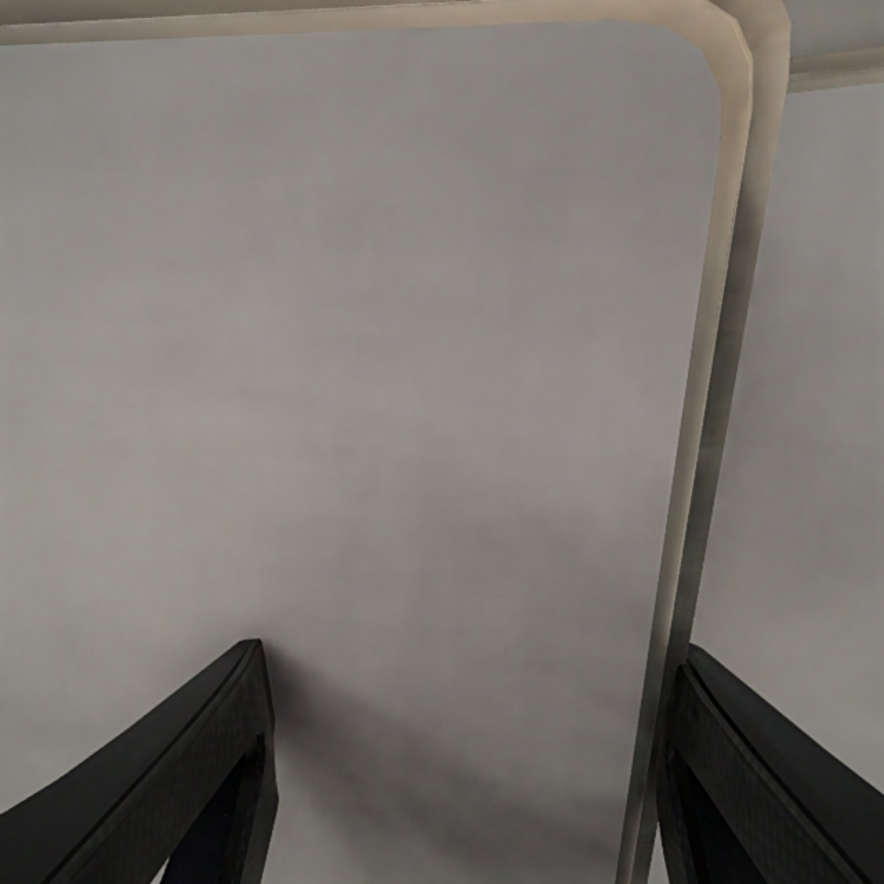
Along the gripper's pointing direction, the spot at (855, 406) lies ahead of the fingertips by 5 centimeters.
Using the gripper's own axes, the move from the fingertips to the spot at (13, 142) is 5 centimeters left, 7 centimeters up and 1 centimeter forward.
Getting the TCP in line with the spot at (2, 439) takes 6 centimeters left and 3 centimeters up.
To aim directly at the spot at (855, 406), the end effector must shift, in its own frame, up.
